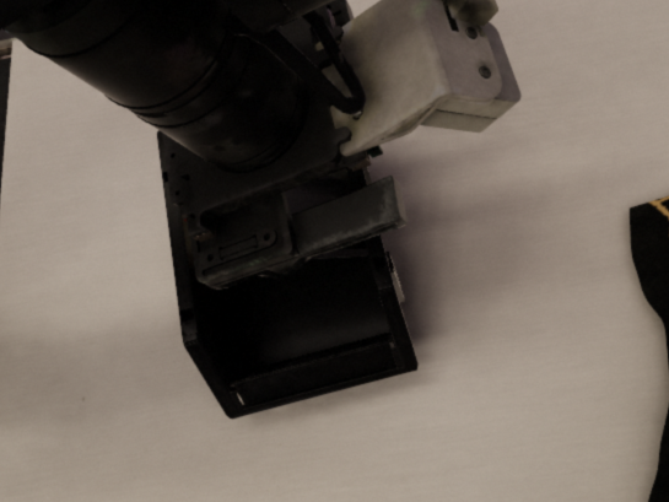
- depth from camera for the spot at pixel column 484, row 460
a) 35 centimetres
b) 52 centimetres
- a
- What's the depth of the spot at pixel column 610, row 77 in this frame?
a) 371 centimetres
b) 41 centimetres
c) 85 centimetres
d) 177 centimetres
- b
- Which is closest to the camera between the spot at pixel column 60, row 88 and the spot at pixel column 421, row 145?
a) the spot at pixel column 421, row 145
b) the spot at pixel column 60, row 88
- a
- Camera-to-spot at pixel column 524, row 34 range?
a) 73 centimetres
b) 43 centimetres
- b
- Say the depth of the spot at pixel column 246, row 328.
a) 26 centimetres
b) 40 centimetres
- b
